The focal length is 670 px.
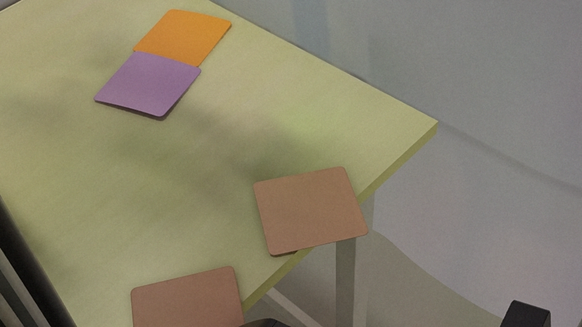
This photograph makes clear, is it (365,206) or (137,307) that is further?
(365,206)

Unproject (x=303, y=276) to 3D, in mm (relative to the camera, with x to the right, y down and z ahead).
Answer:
(28, 253, 1493)

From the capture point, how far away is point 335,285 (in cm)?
147.4

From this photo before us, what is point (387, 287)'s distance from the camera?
1.464 m

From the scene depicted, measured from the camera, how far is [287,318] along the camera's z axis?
1261mm

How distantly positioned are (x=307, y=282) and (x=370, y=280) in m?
0.138

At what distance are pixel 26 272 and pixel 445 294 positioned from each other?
4.499 ft

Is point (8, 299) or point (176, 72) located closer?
point (8, 299)

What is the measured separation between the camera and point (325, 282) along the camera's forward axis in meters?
1.480

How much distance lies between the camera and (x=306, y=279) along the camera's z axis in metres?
1.487

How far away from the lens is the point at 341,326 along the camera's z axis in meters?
1.079

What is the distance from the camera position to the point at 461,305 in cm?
142.6

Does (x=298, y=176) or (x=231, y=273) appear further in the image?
(x=298, y=176)

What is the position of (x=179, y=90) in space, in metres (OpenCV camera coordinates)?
(-0.135, -0.088, 0.808)

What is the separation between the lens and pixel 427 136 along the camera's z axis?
75.6 centimetres

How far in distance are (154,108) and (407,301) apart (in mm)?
852

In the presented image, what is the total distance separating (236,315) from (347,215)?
15.1cm
